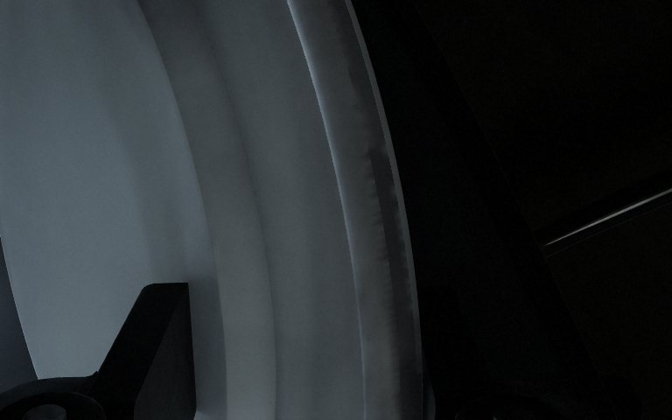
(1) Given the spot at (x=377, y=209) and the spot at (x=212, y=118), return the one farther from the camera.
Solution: the spot at (x=212, y=118)
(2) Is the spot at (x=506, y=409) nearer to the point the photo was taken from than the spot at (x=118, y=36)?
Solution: yep
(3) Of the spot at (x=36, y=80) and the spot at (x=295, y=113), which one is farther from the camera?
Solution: the spot at (x=36, y=80)
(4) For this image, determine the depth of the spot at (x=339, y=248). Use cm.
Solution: roughly 10.8 centimetres
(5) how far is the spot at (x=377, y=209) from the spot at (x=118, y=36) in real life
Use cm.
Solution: roughly 5.9 centimetres
